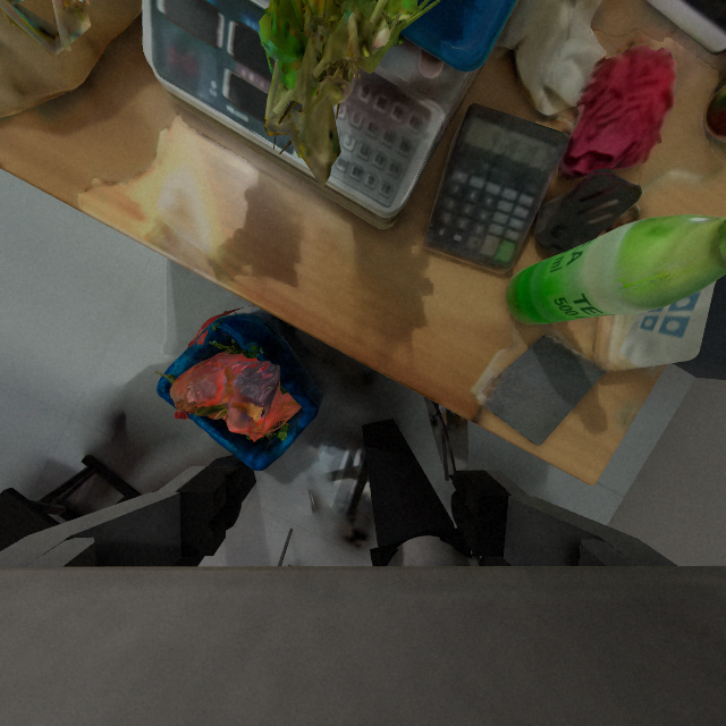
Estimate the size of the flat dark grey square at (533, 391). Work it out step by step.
Physical size ≈ 13.4 cm
Edge pixels: (506, 422), (572, 348)
Apparent size = √((572 - 506)² + (422 - 348)²) = 99 px
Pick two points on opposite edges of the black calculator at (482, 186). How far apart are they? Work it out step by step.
Physical size ≈ 12.5 cm
Edge pixels: (442, 173), (539, 206)
Apparent size = √((539 - 442)² + (206 - 173)²) = 102 px
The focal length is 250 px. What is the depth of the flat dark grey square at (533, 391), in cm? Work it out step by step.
Distance from the camera = focal length × physical size / apparent size = 250 × 13.4 / 99 = 33.8 cm
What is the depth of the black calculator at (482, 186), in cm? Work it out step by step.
Distance from the camera = focal length × physical size / apparent size = 250 × 12.5 / 102 = 30.6 cm
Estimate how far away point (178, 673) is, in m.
0.023
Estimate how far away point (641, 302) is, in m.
0.202
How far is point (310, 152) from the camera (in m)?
0.154
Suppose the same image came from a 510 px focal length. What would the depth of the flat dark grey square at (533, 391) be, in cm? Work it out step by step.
Distance from the camera = focal length × physical size / apparent size = 510 × 13.4 / 99 = 69.0 cm
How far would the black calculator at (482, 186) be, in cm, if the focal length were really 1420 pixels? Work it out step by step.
Distance from the camera = focal length × physical size / apparent size = 1420 × 12.5 / 102 = 174.0 cm
